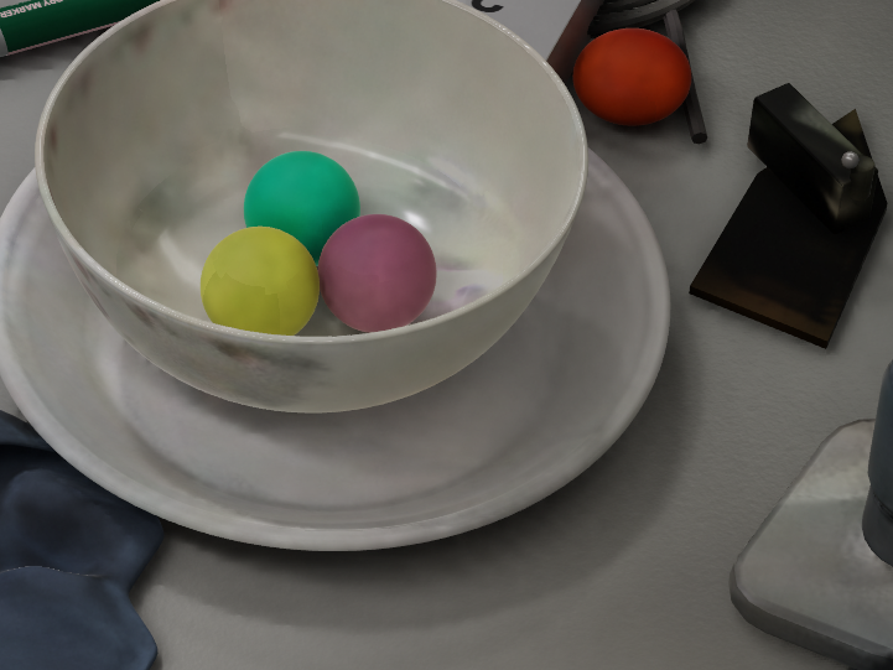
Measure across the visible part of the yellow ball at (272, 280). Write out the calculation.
Real span ~ 3.9 cm
Opposite edges: (201, 270), (319, 287)
Span in pixels = sqrt((319 - 201)**2 + (287 - 270)**2) = 119 px
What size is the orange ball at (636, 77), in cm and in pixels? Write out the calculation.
Real span ~ 4.2 cm
Opposite edges: (573, 77), (691, 77)
Span in pixels = 691 - 573 = 118 px
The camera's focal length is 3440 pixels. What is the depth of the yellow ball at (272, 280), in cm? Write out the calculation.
Distance = focal length * real span / span in pixels = 3440 * 3.9 / 119 = 112.7 cm
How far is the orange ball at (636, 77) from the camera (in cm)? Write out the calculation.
Distance = focal length * real span / span in pixels = 3440 * 4.2 / 118 = 122.4 cm
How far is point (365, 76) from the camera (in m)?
1.19
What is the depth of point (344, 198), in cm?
114.3
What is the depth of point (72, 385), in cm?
112.5
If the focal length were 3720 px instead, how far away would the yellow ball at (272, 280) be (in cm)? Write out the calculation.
Distance = focal length * real span / span in pixels = 3720 * 3.9 / 119 = 121.9 cm
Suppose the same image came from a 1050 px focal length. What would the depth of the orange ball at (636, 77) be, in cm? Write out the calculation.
Distance = focal length * real span / span in pixels = 1050 * 4.2 / 118 = 37.4 cm
